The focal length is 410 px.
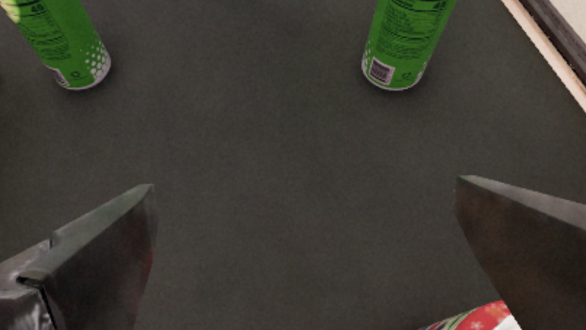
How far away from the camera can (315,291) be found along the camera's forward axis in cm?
29.0

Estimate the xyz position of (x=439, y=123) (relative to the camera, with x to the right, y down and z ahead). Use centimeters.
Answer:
(12.0, -3.5, 35.6)

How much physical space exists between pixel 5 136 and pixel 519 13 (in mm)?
493

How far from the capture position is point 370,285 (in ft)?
0.964

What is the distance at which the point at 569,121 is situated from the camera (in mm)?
360

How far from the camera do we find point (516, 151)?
346mm

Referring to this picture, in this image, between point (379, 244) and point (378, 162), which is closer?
point (379, 244)

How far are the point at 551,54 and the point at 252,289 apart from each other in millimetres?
340

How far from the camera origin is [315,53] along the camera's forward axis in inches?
15.26

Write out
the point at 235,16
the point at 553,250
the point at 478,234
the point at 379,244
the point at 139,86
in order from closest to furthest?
1. the point at 553,250
2. the point at 478,234
3. the point at 379,244
4. the point at 139,86
5. the point at 235,16

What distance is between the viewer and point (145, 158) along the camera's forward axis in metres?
0.332

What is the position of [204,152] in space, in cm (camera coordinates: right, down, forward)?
(-7.4, -1.0, 33.6)

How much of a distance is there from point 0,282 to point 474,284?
0.297m

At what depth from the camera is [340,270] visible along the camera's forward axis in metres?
0.297

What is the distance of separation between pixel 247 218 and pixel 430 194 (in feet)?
0.460

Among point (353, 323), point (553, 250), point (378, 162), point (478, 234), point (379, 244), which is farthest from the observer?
point (378, 162)

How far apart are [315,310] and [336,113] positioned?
0.161 meters

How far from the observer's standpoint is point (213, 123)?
0.349 meters

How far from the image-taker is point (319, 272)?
0.296 meters

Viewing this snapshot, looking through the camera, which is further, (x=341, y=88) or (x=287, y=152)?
(x=341, y=88)

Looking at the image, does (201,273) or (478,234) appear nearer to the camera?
(478,234)

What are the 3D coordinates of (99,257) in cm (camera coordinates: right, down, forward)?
(-3.6, 1.7, 7.5)

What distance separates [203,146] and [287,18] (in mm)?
163
